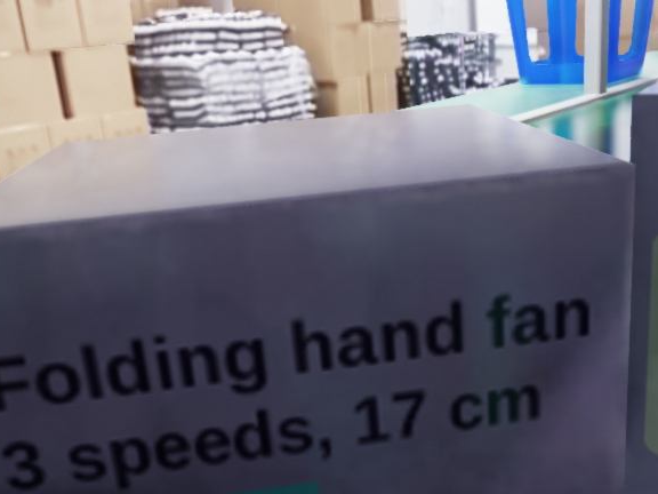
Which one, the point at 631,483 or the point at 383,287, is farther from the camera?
the point at 631,483

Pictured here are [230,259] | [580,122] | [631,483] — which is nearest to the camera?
[230,259]

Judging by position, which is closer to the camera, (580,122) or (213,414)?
(213,414)

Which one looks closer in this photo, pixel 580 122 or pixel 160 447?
pixel 160 447

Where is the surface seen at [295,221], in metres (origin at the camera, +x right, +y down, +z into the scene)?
(-0.004, -0.003, 0.079)

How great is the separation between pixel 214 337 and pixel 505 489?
4.1 centimetres

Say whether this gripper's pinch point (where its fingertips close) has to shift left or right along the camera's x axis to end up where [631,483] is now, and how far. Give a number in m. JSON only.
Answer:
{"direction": "right", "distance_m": 0.061}

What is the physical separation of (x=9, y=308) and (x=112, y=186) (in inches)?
0.82

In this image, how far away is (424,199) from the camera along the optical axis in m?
0.080

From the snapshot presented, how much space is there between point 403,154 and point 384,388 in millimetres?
31

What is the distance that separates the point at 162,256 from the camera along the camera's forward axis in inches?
3.12

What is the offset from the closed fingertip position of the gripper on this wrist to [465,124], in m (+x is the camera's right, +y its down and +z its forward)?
(0.017, -0.057, 0.012)

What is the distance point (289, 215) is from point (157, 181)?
0.023 meters

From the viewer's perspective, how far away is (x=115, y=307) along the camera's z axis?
8.0 centimetres

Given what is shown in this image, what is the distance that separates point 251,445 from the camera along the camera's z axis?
86 mm

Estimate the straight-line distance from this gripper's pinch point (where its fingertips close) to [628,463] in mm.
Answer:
81

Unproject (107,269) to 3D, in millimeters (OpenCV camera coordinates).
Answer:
(-23, 2, 79)

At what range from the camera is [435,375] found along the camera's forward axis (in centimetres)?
8.6

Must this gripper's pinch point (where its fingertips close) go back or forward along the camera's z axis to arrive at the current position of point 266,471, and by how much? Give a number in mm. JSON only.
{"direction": "back", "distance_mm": 19}

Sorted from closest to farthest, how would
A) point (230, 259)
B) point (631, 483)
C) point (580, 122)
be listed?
point (230, 259), point (631, 483), point (580, 122)

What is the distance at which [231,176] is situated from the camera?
0.093m

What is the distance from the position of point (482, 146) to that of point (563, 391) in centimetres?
3.3

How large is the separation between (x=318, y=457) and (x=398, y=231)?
0.029 m

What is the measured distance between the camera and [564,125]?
132.1cm

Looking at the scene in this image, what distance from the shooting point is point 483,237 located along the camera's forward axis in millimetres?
82

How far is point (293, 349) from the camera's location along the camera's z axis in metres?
0.083

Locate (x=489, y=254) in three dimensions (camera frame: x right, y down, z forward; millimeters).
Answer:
(18, 1, 83)
